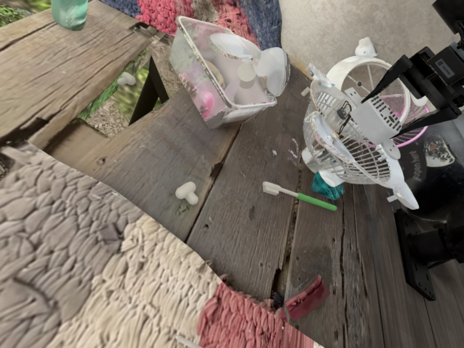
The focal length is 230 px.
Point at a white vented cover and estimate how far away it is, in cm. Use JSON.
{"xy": [386, 127], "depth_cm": 36.0}
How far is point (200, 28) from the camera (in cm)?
35.5
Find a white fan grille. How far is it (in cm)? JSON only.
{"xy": [318, 137], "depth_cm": 29.0}
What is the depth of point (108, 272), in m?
0.18
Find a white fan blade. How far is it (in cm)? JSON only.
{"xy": [229, 45], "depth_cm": 35.8}
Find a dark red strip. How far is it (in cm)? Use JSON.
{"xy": [315, 287], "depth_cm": 30.9}
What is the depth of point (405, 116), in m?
0.60
